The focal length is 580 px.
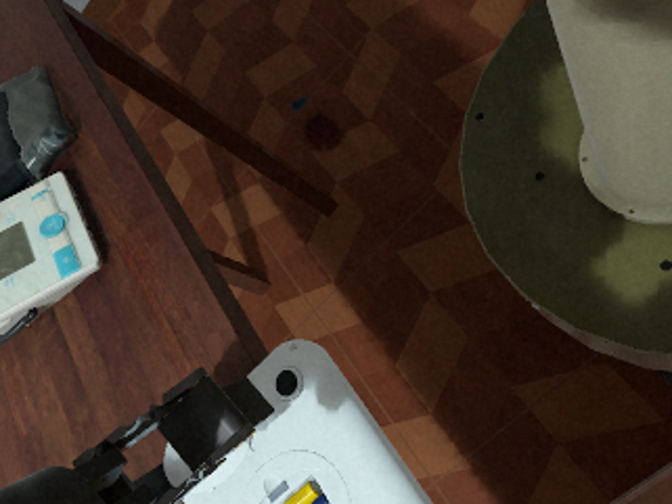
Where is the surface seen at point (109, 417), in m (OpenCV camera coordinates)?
(-0.173, 0.127, 0.428)

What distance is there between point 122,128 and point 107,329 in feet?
0.606

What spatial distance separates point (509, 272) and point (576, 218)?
103 millimetres

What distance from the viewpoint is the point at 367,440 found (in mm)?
307

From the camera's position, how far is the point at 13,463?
0.470 metres

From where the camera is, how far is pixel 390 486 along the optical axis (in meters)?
0.292

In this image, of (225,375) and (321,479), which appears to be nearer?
(321,479)

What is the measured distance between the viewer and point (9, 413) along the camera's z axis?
0.491 m

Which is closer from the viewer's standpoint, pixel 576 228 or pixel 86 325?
pixel 86 325

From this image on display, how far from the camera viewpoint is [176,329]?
41.8 centimetres

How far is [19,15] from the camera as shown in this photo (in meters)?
0.673

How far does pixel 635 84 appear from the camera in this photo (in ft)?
1.518

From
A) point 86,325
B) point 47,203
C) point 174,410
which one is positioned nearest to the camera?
point 174,410

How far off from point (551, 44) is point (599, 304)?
1.188ft

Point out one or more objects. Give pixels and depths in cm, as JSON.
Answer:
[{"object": "white blood pressure monitor", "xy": [7, 256], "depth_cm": 48.4}]

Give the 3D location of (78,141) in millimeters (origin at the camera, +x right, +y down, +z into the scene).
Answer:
(-241, -101, 547)

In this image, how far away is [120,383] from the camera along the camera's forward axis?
1.417ft

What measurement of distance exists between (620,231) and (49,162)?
628 mm
